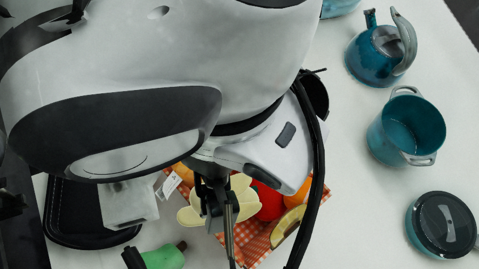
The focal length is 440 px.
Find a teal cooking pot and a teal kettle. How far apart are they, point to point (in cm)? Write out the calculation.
Teal cooking pot: at (411, 136), depth ≈ 83.1 cm
Teal kettle: at (375, 70), depth ≈ 83.2 cm
Gap across the image ≈ 14.2 cm
Depth gap = 83.2 − 83.1 = 0.1 cm
Straight-line distance = √(gap across the image² + depth gap²) = √(14.2² + 0.1²) = 14.2 cm
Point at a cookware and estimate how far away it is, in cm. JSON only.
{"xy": [435, 231], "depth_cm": 72.7}
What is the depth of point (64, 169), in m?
0.218
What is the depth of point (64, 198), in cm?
73.0
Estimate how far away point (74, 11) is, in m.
0.197
